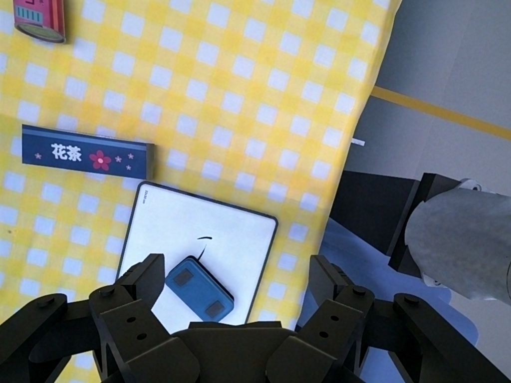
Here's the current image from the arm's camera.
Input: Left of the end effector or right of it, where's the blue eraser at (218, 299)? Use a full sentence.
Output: The lateral correction needed for the blue eraser at (218, 299) is to the left.
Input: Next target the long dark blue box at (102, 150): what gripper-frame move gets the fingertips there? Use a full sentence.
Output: The TCP reaches the long dark blue box at (102, 150) after a tool-frame translation of 18.9cm to the left, 7.5cm up and 20.4cm forward.
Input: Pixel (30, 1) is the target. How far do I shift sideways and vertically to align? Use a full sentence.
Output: To line the gripper up with pixel (30, 1), it should move 25.1cm to the left and 25.3cm up.
